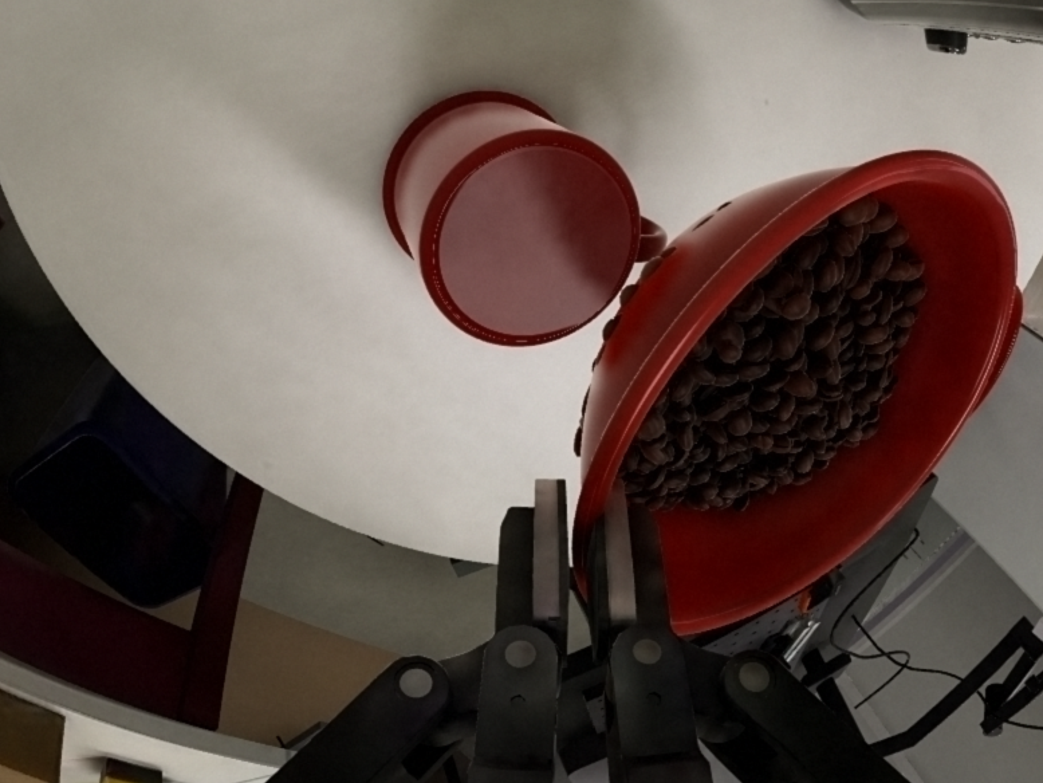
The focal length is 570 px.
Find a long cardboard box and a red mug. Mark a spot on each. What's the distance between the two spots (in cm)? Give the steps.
Long cardboard box: at (16, 742), depth ≈ 28.3 cm
Red mug: at (485, 219), depth ≈ 17.6 cm
Difference across the image ≈ 61.0 cm
Depth difference = 28.3 - 17.6 = 10.7 cm
Straight-line distance = √(difference across the image² + depth difference²) = √(61.0² + 10.7²) = 61.9 cm
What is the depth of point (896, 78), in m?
0.288
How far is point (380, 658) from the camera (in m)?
1.693
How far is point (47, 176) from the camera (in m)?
0.167
